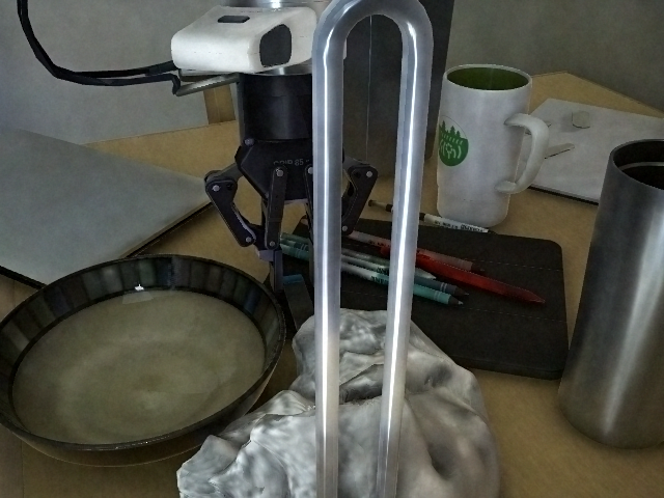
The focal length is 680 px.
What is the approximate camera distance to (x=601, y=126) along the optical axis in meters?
0.913

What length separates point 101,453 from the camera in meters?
0.381

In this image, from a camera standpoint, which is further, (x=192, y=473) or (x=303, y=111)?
(x=303, y=111)

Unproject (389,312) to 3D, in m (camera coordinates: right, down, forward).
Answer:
(0.023, 0.026, 0.274)

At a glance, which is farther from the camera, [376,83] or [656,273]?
[376,83]

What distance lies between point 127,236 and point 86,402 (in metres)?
0.211

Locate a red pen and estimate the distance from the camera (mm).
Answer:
[478,280], 582 mm

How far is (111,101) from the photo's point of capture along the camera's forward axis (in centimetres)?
222.2

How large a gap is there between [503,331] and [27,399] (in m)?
0.349

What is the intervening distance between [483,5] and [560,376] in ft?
3.310

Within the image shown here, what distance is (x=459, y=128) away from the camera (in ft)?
2.117

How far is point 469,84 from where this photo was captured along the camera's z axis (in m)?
0.694

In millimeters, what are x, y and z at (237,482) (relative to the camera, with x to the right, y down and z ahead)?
(-52, 128, 375)

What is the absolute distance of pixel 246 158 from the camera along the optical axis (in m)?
0.504

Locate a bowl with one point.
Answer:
(153, 334)

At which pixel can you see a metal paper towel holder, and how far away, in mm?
(328, 40), 203 mm

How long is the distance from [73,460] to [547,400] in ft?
1.044

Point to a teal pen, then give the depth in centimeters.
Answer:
(360,274), 59.7 centimeters

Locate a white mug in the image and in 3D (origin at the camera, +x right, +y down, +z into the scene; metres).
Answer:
(465,195), at (0.132, -0.053, 0.678)

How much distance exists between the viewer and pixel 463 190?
676 millimetres

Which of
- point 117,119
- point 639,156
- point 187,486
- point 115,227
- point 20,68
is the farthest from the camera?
point 117,119

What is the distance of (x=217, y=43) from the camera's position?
1.361 ft
